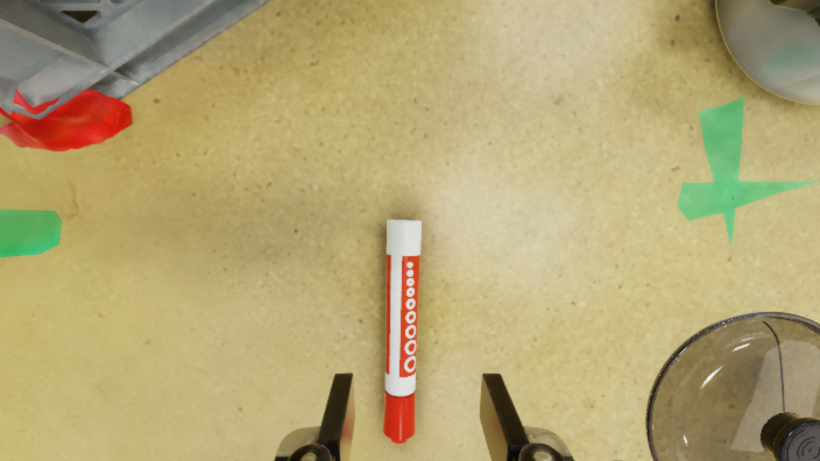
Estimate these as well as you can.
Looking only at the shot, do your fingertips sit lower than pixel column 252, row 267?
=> Yep
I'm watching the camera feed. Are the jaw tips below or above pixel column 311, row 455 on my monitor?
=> Above
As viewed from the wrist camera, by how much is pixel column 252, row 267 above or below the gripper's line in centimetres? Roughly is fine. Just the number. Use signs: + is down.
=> -3
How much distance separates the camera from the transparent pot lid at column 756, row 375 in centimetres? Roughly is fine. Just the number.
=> 19
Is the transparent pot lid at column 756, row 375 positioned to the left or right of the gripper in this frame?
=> right
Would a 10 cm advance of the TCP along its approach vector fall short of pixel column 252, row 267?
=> Nope
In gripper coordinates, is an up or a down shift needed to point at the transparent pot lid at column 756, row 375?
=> down
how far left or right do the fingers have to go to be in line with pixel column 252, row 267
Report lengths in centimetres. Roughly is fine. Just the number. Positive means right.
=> -9
